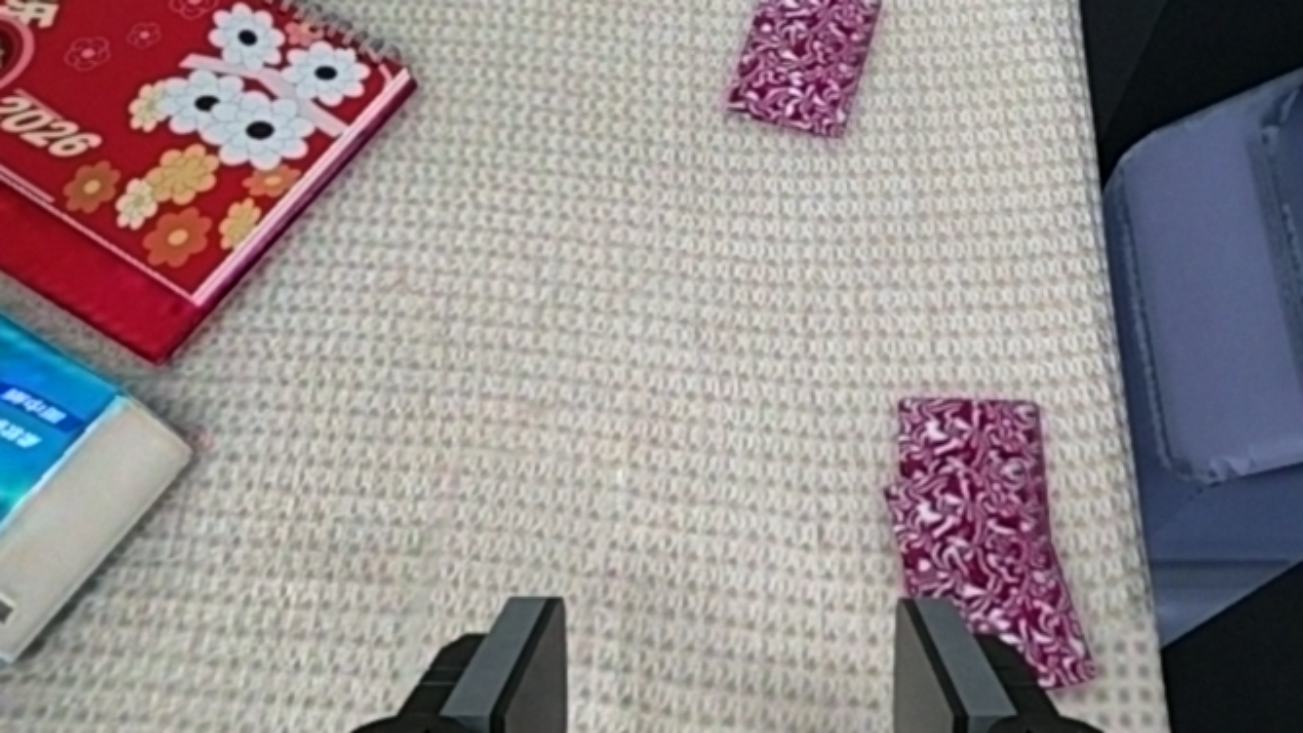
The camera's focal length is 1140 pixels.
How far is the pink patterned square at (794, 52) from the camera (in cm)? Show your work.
Real size ~ 5.7 cm
Edge pixels: (747, 38), (862, 72)
Size in pixels = sqrt((862 - 747)**2 + (72 - 38)**2) = 120 px
Distance from the camera = focal length * real size / size in pixels = 1140 * 5.7 / 120 = 54.1 cm
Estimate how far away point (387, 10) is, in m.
0.549
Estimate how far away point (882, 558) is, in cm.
43.5
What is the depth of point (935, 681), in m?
0.125
